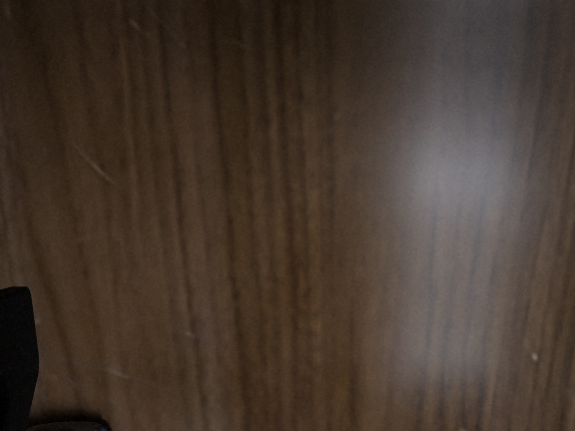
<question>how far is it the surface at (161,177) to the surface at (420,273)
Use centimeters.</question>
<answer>Somewhere around 7.9 centimeters.</answer>
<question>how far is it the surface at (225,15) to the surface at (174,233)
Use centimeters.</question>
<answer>Somewhere around 6.5 centimeters.</answer>
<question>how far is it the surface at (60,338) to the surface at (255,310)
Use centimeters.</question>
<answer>Somewhere around 6.3 centimeters.</answer>
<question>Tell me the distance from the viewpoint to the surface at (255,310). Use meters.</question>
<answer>0.242 meters, roughly.</answer>
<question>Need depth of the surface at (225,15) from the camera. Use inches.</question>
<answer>Estimated at 8.3 inches.</answer>
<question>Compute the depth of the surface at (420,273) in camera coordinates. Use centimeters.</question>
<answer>I'd say 23.4 centimeters.</answer>
